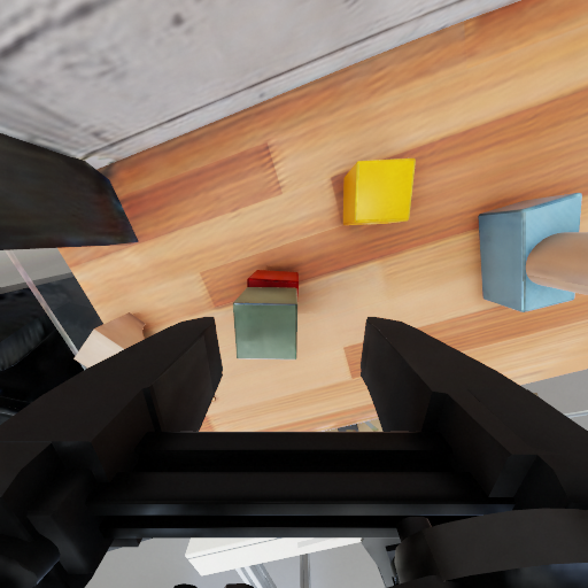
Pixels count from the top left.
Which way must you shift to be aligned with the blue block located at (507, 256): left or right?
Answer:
right
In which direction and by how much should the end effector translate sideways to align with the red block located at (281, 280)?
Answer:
left 0.6 cm
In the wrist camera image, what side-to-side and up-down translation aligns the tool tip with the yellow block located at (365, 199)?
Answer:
right 3.7 cm, up 5.3 cm
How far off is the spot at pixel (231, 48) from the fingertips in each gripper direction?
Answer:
left 2.4 cm, up 10.7 cm, forward 4.5 cm
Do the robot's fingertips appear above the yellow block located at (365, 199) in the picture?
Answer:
no
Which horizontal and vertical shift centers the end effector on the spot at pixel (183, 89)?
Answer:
left 5.0 cm, up 9.9 cm
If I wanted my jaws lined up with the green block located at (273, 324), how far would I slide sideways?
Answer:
left 0.9 cm
